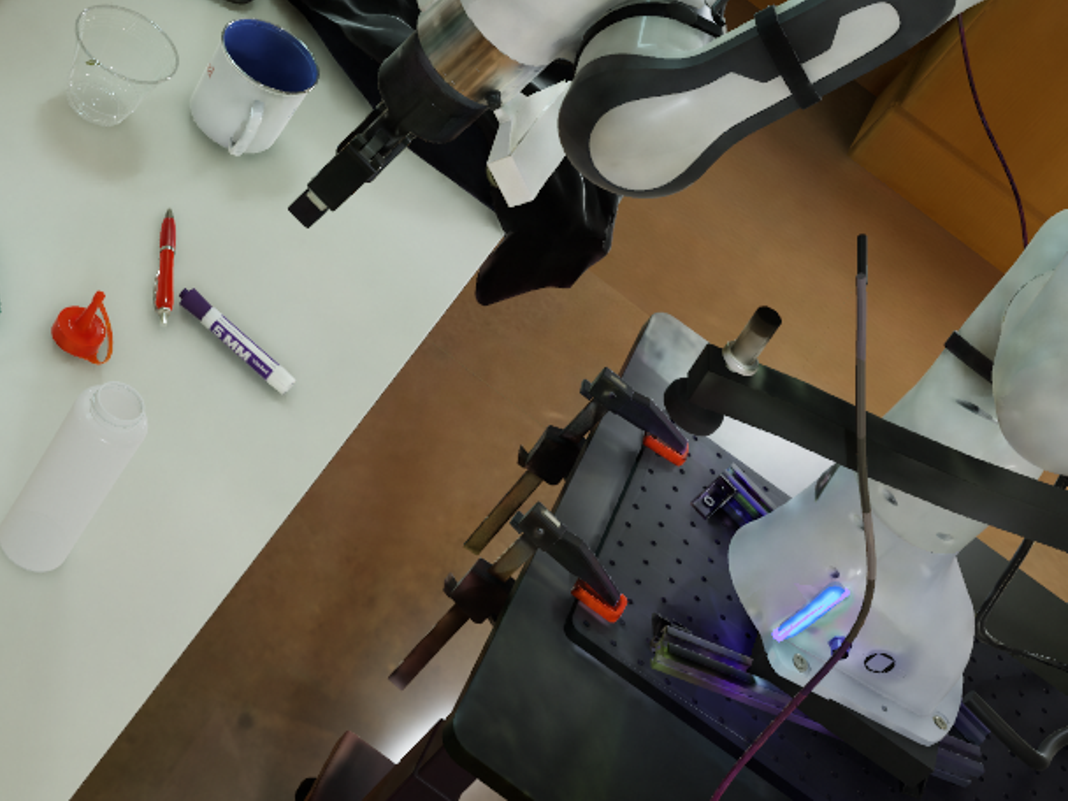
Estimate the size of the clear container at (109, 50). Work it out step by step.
Physical size ≈ 10.4 cm
Edges: (68, 102), (150, 20)
Apparent size = sqrt((150 - 68)^2 + (102 - 20)^2) = 116 px
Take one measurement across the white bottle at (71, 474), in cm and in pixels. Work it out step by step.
Physical size ≈ 5.1 cm
Edges: (42, 455), (105, 496)
Apparent size = sqrt((105 - 42)^2 + (496 - 455)^2) = 75 px
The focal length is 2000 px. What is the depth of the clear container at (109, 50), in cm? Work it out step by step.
Depth = focal length * physical size / apparent size = 2000 * 10.4 / 116 = 179.3 cm
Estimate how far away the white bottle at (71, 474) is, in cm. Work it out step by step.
Depth = focal length * physical size / apparent size = 2000 * 5.1 / 75 = 136.0 cm
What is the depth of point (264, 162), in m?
1.852
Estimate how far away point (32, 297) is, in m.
1.594
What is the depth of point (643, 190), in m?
1.286
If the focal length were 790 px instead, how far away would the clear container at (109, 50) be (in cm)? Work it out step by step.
Depth = focal length * physical size / apparent size = 790 * 10.4 / 116 = 70.8 cm
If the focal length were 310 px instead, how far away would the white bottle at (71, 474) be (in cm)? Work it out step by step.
Depth = focal length * physical size / apparent size = 310 * 5.1 / 75 = 21.1 cm
